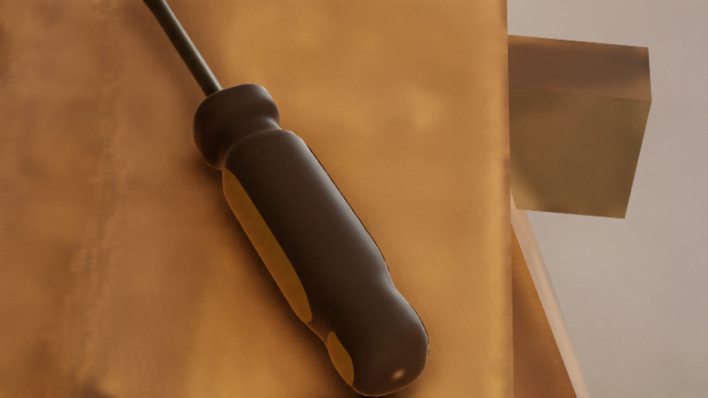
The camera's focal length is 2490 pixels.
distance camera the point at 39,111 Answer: Looks like 56.4 cm.
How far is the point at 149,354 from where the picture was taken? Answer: 51.4 cm.
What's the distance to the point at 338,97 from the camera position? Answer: The depth is 57.1 cm.
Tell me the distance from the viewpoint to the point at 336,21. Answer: Approximately 59.0 cm.
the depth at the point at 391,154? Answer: Around 55.9 cm.
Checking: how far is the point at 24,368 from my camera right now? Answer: It's about 50.9 cm away.
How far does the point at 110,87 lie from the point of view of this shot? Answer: Close to 57.1 cm.
